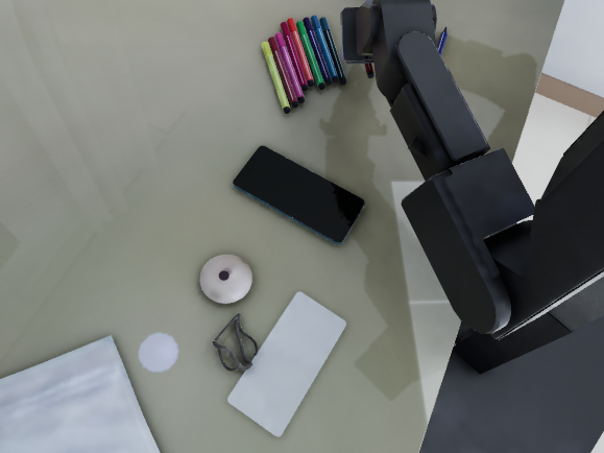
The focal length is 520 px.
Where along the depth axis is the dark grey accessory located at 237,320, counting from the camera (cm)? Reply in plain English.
58.4 cm from the camera.
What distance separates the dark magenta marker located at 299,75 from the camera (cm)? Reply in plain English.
The dark magenta marker located at 299,75 sits about 75.7 cm away.
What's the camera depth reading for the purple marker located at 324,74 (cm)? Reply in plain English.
76.3 cm.
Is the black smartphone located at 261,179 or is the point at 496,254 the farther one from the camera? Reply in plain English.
The black smartphone located at 261,179 is deeper.
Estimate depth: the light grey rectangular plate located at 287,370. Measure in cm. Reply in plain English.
Somewhere near 57.7 cm.
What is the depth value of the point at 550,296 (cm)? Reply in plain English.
Roughly 44.9 cm.
